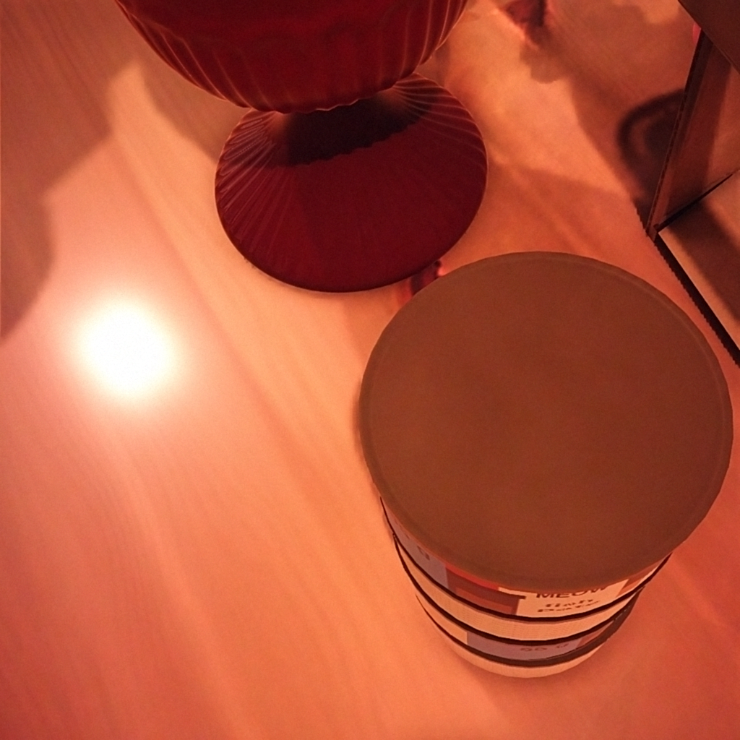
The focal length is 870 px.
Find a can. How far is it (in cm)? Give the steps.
Location: (561, 411)
Edges: (409, 554), (671, 299)
Apparent size = sqrt((671 - 409)^2 + (554 - 299)^2) = 366 px
Physical size: about 7.0 cm
Depth = focal length * physical size / apparent size = 870 * 7.0 / 366 = 16.6 cm
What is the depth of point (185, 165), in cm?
36.9
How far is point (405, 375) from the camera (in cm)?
16.7
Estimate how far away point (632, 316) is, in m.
0.168
